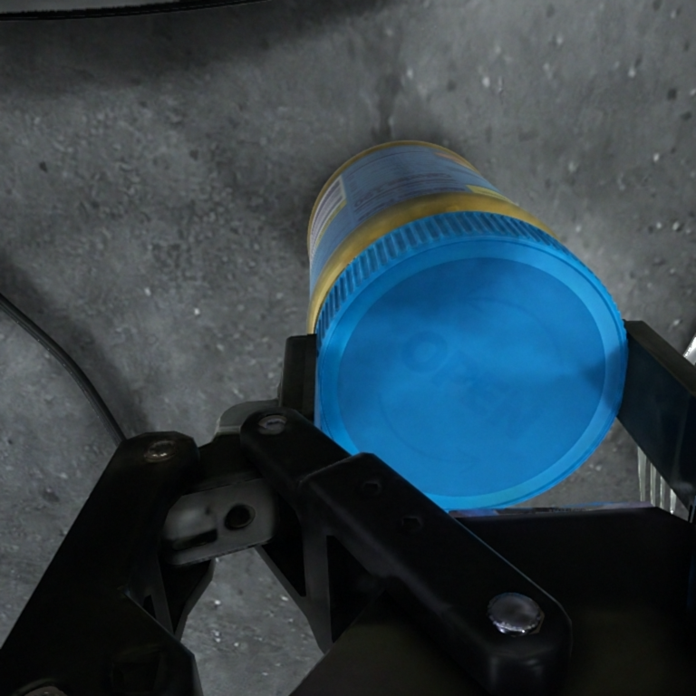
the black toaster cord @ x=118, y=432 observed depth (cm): 29
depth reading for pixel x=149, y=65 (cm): 24
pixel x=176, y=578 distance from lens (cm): 12
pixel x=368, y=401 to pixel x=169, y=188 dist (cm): 15
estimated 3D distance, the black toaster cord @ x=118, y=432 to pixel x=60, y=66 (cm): 15
